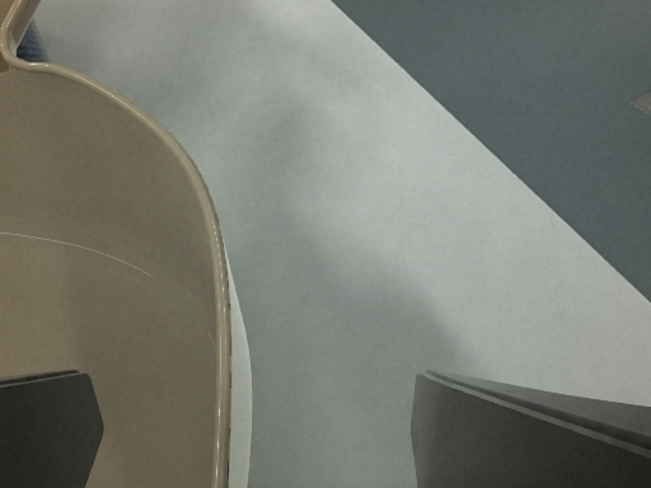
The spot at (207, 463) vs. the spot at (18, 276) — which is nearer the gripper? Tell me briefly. The spot at (207, 463) — that one's closer.
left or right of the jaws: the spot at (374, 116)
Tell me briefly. Should be right.
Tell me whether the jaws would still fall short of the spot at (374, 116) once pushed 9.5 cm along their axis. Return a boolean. true
